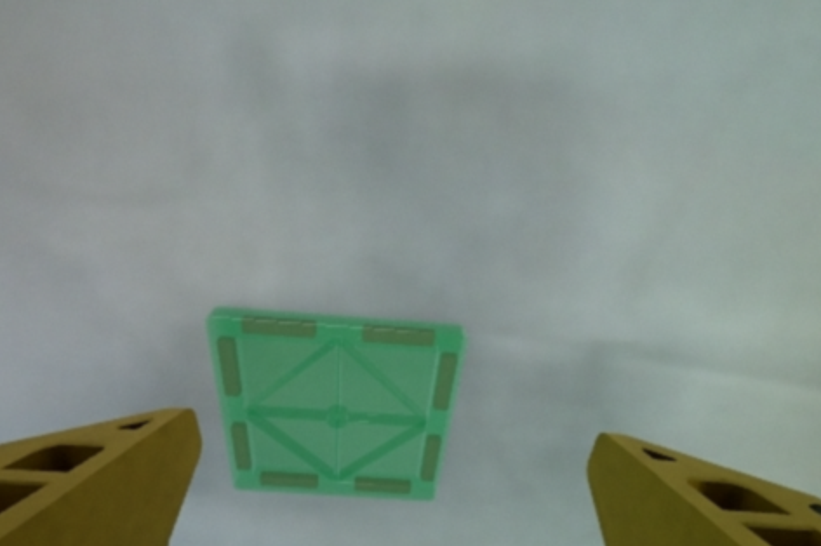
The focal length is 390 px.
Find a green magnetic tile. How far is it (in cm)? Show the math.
Pixel: (357, 411)
Edges: (217, 397), (451, 414)
Size in pixels = sqrt((451 - 217)^2 + (414 - 397)^2) = 235 px
Real size ≈ 7.4 cm
Depth = focal length * real size / size in pixels = 390 * 7.4 / 235 = 12.3 cm
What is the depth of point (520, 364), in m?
0.123
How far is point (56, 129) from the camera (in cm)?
9.1
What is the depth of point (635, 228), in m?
0.102
